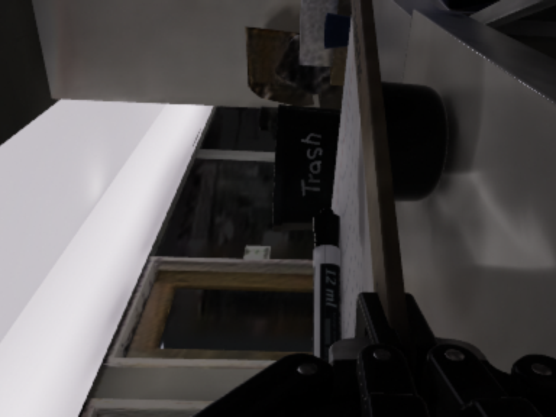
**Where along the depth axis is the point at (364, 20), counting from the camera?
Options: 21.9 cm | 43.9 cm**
21.9 cm

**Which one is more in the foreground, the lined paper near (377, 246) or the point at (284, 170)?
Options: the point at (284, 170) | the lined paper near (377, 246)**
the lined paper near (377, 246)

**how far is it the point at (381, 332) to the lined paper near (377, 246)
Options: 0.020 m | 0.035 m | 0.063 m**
0.035 m

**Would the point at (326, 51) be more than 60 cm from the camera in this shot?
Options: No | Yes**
Yes

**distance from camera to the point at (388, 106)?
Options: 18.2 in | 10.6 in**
18.2 in

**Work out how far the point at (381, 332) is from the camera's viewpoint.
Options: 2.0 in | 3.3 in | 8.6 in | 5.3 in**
5.3 in

